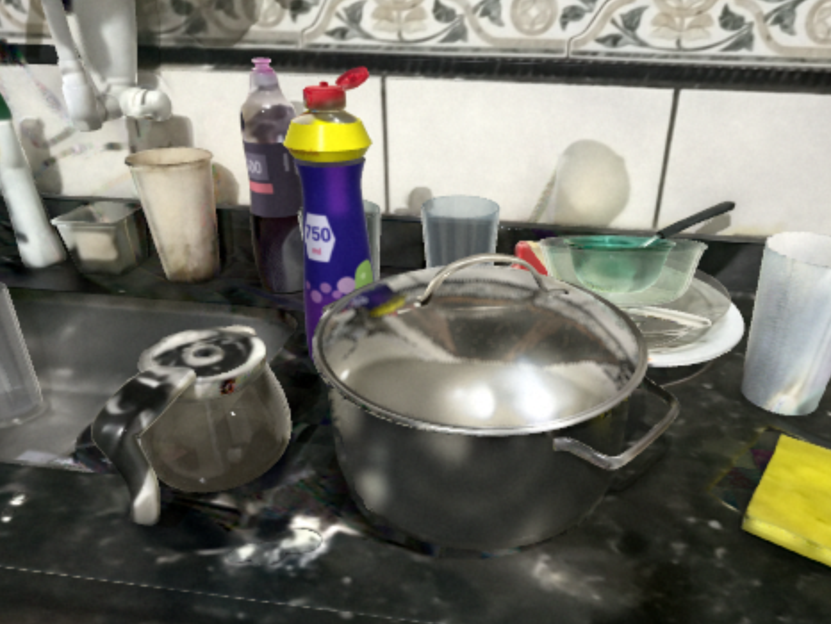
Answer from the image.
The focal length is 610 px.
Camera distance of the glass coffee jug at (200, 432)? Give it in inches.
16.6 in

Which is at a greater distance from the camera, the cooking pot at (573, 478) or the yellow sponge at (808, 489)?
The yellow sponge

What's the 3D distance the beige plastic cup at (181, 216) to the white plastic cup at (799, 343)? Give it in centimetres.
68.1 cm

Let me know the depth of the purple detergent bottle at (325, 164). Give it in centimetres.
52.3 cm

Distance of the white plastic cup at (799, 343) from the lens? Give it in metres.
0.513 m

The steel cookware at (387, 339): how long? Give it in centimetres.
23.0 cm

